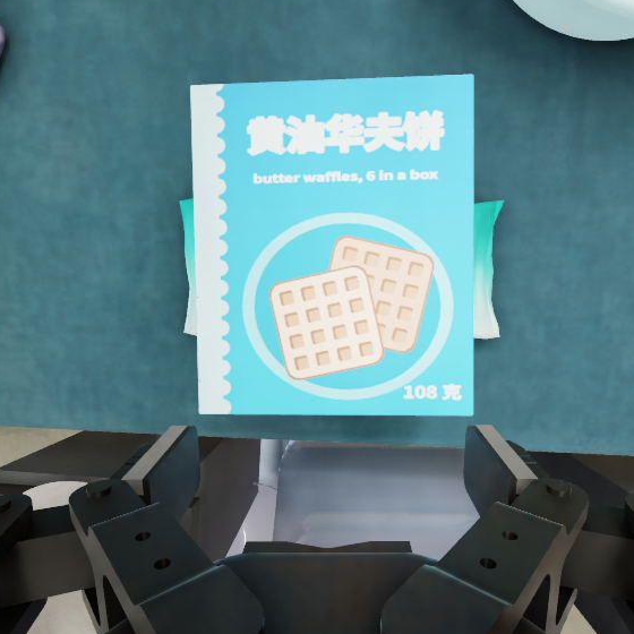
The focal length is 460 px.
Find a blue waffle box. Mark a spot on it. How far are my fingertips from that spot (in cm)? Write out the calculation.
Where the fingertips would meet: pixel (332, 446), depth ≈ 15.2 cm
Blue waffle box: pixel (383, 169), depth ≈ 21.9 cm
Ahead = object depth − fingertip depth = 21.9 − 15.2 = 6.7 cm
Right of the fingertips ≈ 2.4 cm
Down from the fingertips ≈ -11.9 cm
Total distance = √(ahead² + right² + down²) = √(6.7² + 2.4² + (-11.9)²) = 13.9 cm
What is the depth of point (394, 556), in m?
0.081
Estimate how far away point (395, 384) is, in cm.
22.7
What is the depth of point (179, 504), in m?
0.128
